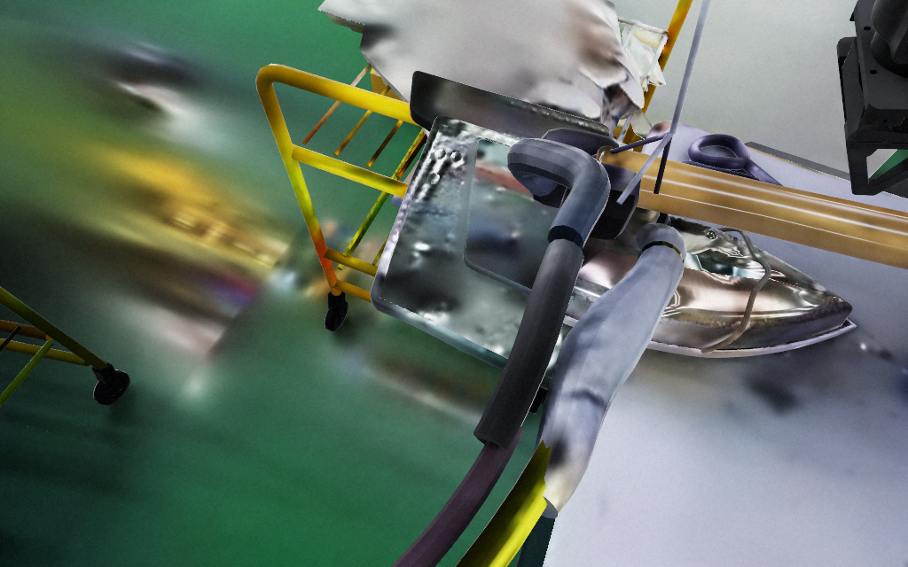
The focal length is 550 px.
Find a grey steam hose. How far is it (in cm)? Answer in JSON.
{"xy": [612, 326], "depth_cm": 22.6}
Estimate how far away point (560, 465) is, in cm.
18.5
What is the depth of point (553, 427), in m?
0.195
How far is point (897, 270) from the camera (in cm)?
43.0
